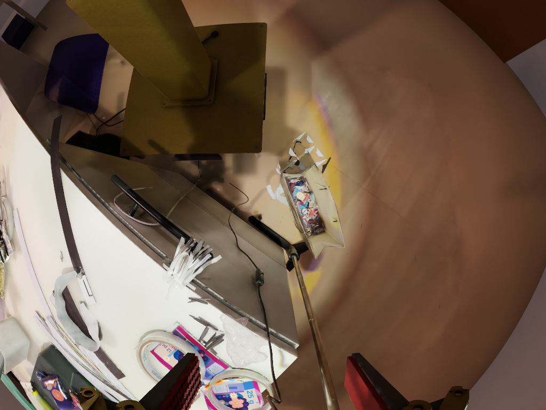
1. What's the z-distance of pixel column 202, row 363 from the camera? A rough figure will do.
~26 centimeters
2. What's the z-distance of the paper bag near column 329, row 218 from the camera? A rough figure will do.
~82 centimeters
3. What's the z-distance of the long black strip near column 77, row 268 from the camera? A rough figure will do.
~26 centimeters
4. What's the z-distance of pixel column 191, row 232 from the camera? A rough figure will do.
~44 centimeters
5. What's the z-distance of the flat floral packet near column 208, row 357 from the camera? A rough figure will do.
~26 centimeters
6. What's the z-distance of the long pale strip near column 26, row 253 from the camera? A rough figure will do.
~26 centimeters
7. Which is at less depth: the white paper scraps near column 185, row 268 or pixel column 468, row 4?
The white paper scraps near column 185, row 268
